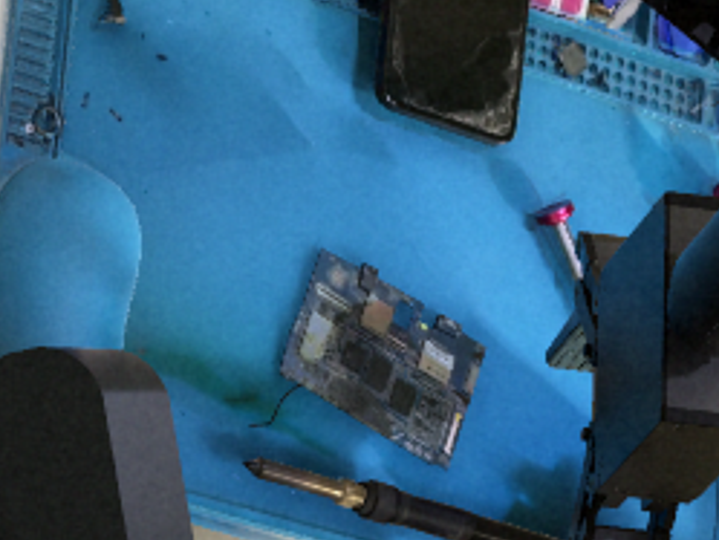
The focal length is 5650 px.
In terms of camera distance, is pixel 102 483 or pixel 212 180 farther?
pixel 212 180

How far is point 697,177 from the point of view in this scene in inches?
98.41

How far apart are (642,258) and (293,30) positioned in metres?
0.27

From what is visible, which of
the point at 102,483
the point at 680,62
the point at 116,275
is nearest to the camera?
the point at 102,483

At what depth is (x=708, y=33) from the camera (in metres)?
2.00

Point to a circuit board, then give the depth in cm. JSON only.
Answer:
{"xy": [359, 324], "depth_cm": 236.2}

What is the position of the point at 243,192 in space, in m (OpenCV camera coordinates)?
(-0.048, -0.032, 2.343)

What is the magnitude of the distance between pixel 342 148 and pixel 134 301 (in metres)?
0.13

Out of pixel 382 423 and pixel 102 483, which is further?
pixel 382 423

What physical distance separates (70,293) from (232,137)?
12.5 centimetres

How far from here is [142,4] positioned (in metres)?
2.33

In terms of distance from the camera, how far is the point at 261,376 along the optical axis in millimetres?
2330

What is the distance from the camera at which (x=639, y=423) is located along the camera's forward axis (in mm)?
2134

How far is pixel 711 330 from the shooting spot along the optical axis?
6.840ft

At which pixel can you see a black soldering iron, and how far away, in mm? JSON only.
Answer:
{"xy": [451, 521], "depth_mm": 2357}

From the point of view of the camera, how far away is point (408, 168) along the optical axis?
2.40 meters

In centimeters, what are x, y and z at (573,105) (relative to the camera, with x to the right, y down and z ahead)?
(9.3, -7.2, 246.3)

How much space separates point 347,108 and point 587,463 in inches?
9.57

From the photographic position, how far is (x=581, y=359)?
2.31 m
